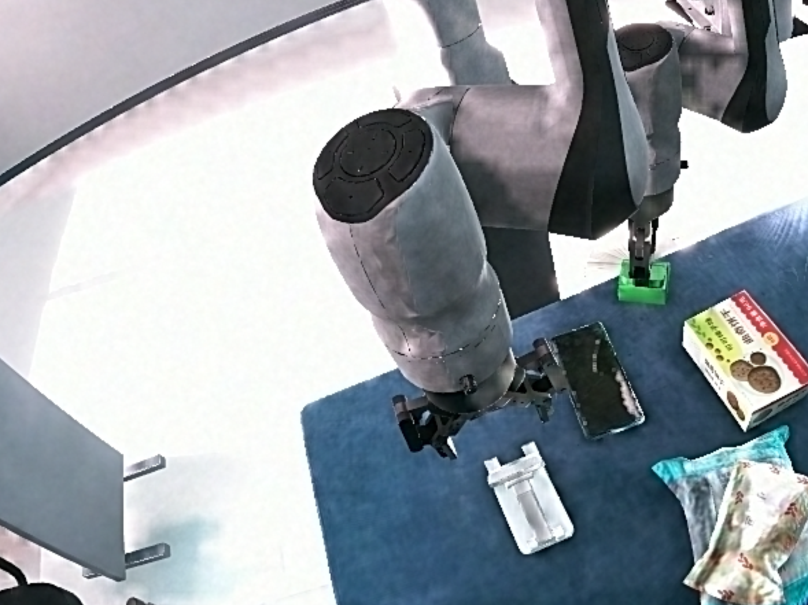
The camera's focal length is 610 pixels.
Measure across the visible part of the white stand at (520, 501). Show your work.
Real size ~ 6.5 cm
Endpoints: (503, 510), (554, 487)
Apparent size = sqrt((554 - 503)**2 + (510 - 487)**2) = 56 px
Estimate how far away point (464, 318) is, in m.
0.36
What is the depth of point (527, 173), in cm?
34.9
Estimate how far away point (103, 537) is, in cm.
138.8
